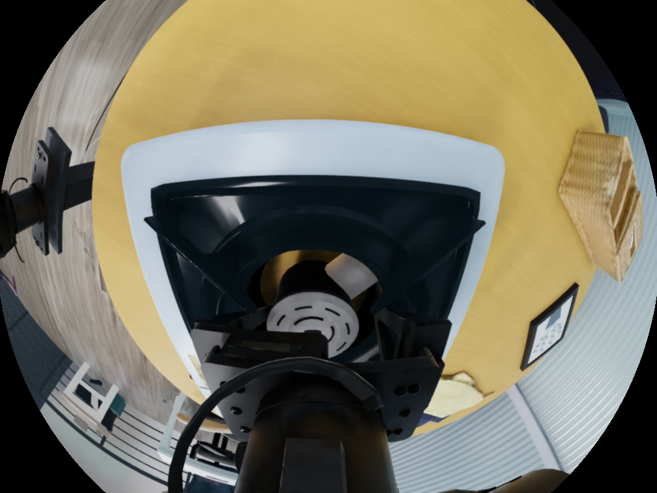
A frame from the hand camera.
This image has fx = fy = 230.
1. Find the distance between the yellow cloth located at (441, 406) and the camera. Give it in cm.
35.8 cm or so.
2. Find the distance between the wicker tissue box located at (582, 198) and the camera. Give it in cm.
15.6 cm or so.
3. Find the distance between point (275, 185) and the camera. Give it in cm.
11.6 cm or so.
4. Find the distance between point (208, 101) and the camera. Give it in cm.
16.0 cm or so.
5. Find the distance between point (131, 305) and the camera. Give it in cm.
25.1 cm or so.
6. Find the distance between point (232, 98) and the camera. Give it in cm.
16.1 cm or so.
